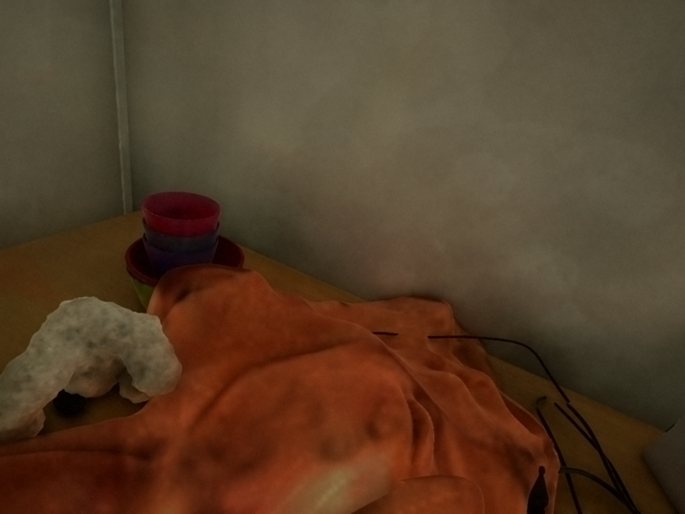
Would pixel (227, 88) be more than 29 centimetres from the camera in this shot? yes
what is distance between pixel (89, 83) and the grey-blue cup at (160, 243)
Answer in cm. 32.9 centimetres
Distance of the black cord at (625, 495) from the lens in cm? 28.6 centimetres
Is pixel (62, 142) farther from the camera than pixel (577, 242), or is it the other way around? pixel (62, 142)
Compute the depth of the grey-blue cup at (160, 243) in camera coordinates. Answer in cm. 33.7 centimetres
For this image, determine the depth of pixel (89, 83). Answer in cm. 48.4 centimetres
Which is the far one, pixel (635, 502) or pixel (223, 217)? pixel (223, 217)
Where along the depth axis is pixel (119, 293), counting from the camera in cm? 38.0 centimetres
